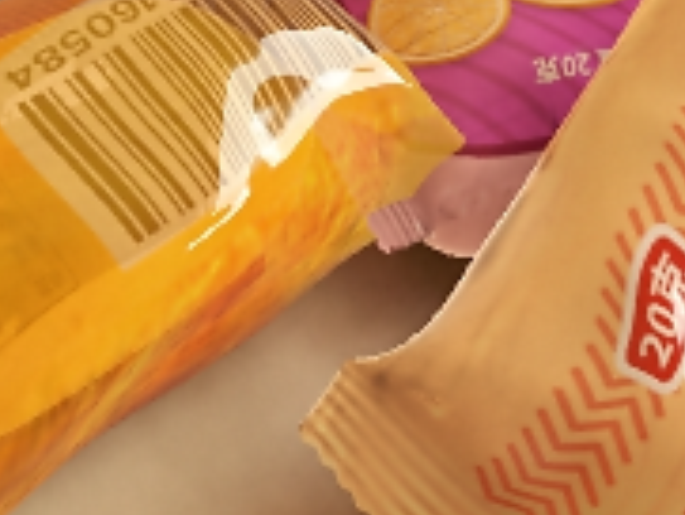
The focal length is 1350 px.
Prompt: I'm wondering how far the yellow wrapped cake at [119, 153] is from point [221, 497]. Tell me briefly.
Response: That's roughly 1.7 in.

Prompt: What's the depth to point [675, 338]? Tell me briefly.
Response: Its depth is about 4.7 in.

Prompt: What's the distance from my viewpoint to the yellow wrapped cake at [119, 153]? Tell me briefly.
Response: 5.1 in from the camera.

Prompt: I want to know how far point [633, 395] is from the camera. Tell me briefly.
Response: I'd say 4.6 in.

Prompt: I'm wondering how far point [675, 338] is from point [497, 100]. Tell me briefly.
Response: roughly 2.1 in

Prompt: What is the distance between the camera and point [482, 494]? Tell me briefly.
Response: Depth: 4.9 in.

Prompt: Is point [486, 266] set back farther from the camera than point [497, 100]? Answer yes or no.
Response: no

